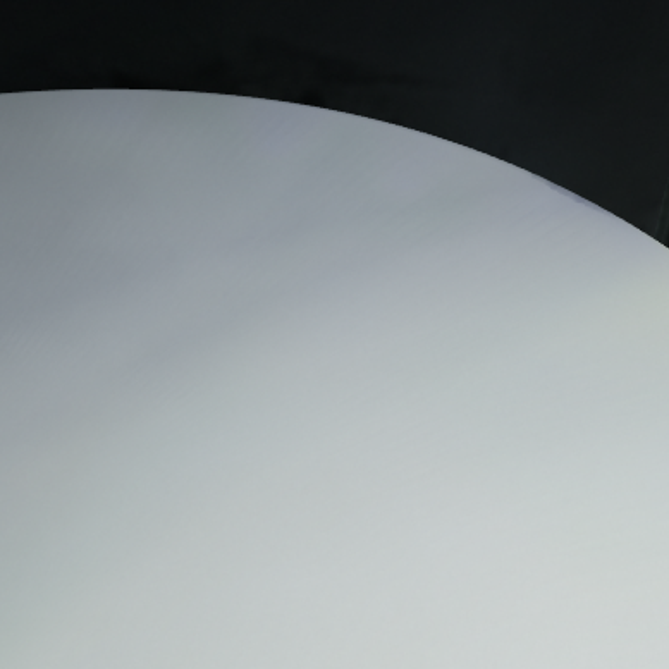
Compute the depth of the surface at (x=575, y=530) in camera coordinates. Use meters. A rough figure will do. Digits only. 0.29
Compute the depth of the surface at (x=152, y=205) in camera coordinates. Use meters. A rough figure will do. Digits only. 0.49
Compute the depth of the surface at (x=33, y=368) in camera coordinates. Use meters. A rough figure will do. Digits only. 0.39
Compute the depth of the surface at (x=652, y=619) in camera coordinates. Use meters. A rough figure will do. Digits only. 0.25
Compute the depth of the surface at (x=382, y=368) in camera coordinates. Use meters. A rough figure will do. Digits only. 0.37
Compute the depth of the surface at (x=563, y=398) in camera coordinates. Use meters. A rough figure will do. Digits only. 0.34
